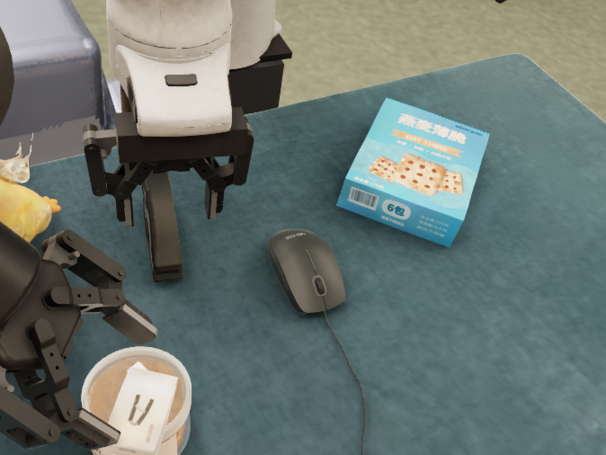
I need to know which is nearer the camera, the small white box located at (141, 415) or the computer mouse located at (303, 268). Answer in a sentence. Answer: Comparing the small white box located at (141, 415) and the computer mouse located at (303, 268), the smaller distance from the camera belongs to the small white box.
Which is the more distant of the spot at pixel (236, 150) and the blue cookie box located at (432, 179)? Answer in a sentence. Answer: Between the spot at pixel (236, 150) and the blue cookie box located at (432, 179), the object deeper in the scene is the blue cookie box located at (432, 179).
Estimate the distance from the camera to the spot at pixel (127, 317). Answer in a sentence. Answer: From where the picture was taken, the spot at pixel (127, 317) is about 0.567 meters away.
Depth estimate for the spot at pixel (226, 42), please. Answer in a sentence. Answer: Measured from the camera, the spot at pixel (226, 42) is 0.548 meters away.
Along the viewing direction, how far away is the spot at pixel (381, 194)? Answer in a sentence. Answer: By my estimate, the spot at pixel (381, 194) is 0.810 meters from the camera.
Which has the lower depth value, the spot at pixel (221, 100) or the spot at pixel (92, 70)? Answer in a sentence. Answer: Looking at the spot at pixel (221, 100) and the spot at pixel (92, 70), what sits nearer the lens is the spot at pixel (221, 100).
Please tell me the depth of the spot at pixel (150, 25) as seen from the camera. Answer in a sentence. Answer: The depth of the spot at pixel (150, 25) is 0.509 meters.
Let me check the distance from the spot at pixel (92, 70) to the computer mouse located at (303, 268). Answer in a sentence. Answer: From the spot at pixel (92, 70) to the computer mouse located at (303, 268) it is 0.428 meters.
